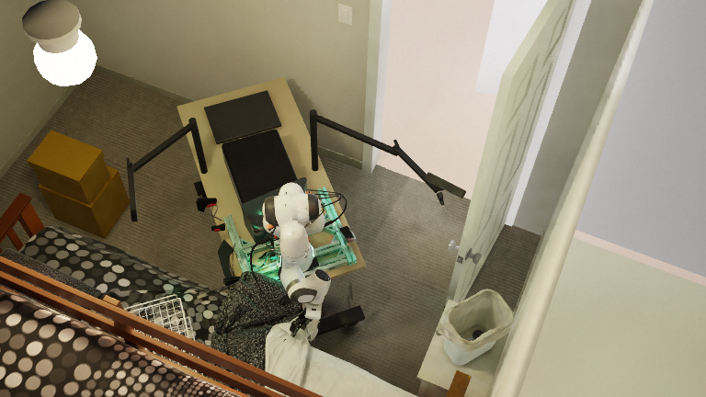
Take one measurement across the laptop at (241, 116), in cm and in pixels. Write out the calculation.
True span ≈ 33.7 cm
Opposite edges: (210, 126), (274, 107)
Span in pixels = sqrt((274 - 210)^2 + (126 - 107)^2) = 67 px
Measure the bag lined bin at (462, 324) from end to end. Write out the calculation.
True span ≈ 32.8 cm
Opposite edges: (444, 343), (508, 305)
Span in pixels = sqrt((508 - 444)^2 + (343 - 305)^2) = 74 px
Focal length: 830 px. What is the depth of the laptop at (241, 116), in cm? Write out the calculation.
Depth = focal length * true span / span in pixels = 830 * 33.7 / 67 = 417.5 cm
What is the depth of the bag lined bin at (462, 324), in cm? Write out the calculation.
Depth = focal length * true span / span in pixels = 830 * 32.8 / 74 = 367.9 cm
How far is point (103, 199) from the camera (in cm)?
443.1
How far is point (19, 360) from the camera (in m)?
2.495
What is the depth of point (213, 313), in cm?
360.9
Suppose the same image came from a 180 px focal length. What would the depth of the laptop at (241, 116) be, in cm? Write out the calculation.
Depth = focal length * true span / span in pixels = 180 * 33.7 / 67 = 90.5 cm
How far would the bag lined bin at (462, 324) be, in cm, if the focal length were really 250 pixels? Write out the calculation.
Depth = focal length * true span / span in pixels = 250 * 32.8 / 74 = 110.8 cm
